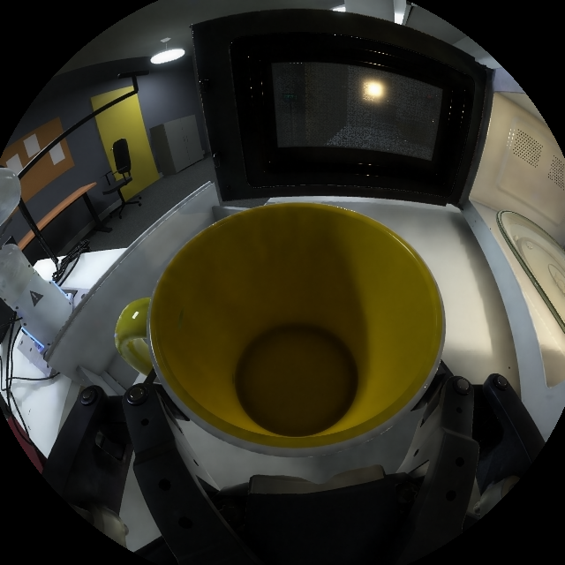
<question>What's the camera depth reading for pixel (466, 345), in cm? Roughly is fine. Format: JSON</question>
<answer>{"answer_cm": 12}</answer>
<question>please estimate depth for pixel (116, 310)
Use cm. Roughly is fine. Format: JSON</question>
<answer>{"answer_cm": 33}</answer>
<question>The glass turntable plate at (509, 227) is how far from the camera, in cm? Roughly is fine. Format: JSON</question>
<answer>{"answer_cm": 15}</answer>
